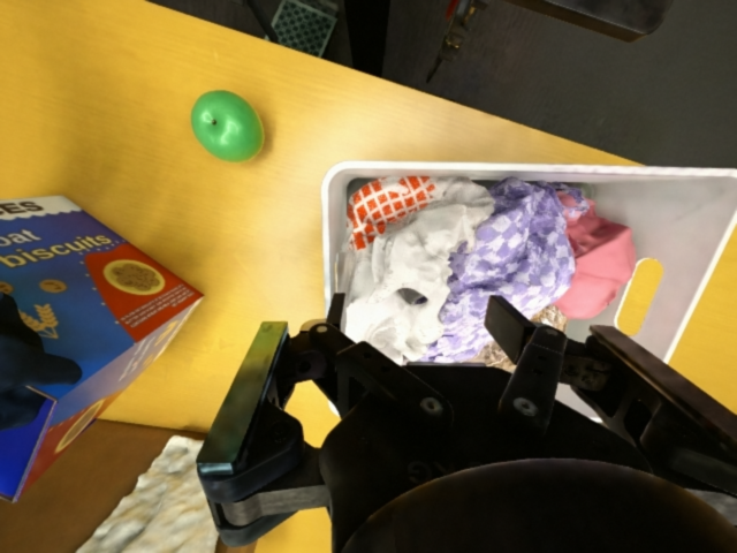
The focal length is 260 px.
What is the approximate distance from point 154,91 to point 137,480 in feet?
2.001

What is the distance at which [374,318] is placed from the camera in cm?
26.9

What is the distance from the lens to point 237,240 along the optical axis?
411mm

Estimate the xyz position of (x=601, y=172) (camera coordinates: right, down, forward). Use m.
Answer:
(0.201, -0.090, 0.227)

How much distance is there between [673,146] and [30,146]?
1845 millimetres

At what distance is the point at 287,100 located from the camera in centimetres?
34.7

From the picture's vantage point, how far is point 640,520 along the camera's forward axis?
32 mm

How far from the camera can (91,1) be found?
311mm

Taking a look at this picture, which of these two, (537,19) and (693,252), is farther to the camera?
(537,19)

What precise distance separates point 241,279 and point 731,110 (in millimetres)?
1813

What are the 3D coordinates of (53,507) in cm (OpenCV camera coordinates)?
(-47.7, 35.0, 39.9)

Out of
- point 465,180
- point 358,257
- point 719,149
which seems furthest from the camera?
point 719,149

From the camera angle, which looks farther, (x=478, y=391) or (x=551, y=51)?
(x=551, y=51)

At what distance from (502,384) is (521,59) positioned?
128.8 cm

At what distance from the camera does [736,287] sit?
0.443 m

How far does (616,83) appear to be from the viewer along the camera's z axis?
3.196ft

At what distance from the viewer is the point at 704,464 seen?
65 millimetres

